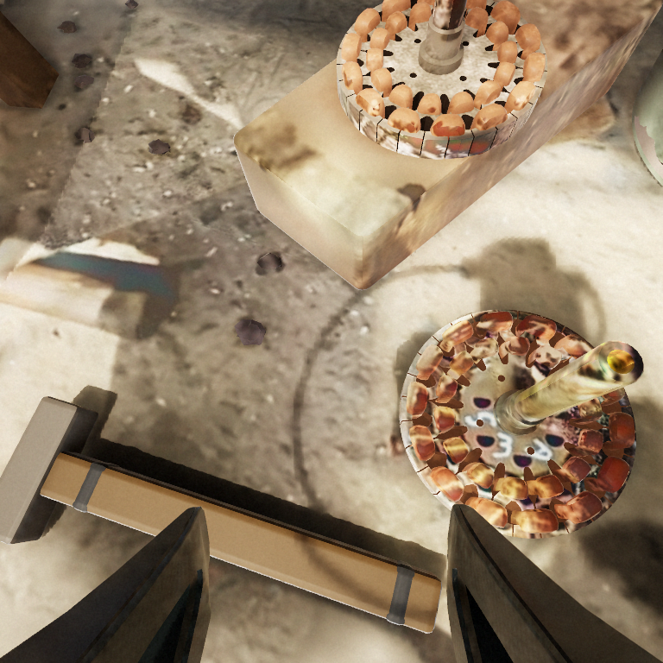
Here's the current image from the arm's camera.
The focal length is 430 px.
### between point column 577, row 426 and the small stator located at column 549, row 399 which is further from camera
point column 577, row 426

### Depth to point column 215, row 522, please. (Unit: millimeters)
235 millimeters

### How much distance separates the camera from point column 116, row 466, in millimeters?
261 millimeters

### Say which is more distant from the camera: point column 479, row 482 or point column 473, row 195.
point column 473, row 195

